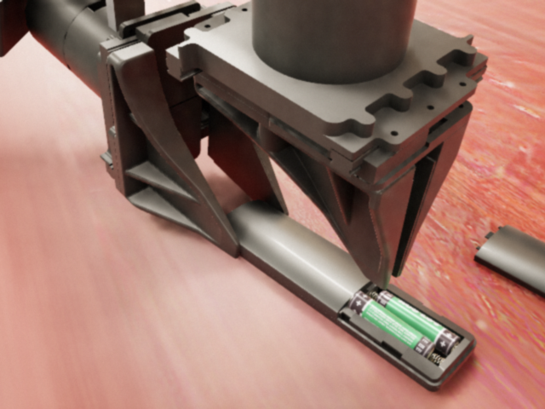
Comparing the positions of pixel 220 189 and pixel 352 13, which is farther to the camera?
pixel 220 189

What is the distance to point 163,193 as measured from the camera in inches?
13.23

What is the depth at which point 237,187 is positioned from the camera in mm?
372

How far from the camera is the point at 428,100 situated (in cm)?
19.1

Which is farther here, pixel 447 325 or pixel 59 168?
pixel 59 168

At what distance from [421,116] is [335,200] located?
0.064 m

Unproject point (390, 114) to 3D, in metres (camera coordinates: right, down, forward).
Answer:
(0.039, -0.030, 0.185)

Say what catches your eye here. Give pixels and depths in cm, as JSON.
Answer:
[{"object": "black remote control", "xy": [331, 280], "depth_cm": 28.2}]

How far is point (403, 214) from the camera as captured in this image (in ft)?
0.697

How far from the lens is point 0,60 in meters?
0.554

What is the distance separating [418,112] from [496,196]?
19.3 centimetres

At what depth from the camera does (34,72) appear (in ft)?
1.739

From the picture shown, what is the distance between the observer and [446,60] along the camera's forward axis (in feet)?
0.671

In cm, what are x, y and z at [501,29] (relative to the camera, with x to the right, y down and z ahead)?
(23.4, -17.9, 57.1)

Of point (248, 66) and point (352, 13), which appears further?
point (248, 66)

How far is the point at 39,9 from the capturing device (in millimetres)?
352

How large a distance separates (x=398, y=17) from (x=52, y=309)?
224mm

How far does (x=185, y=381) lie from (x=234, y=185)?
0.497ft
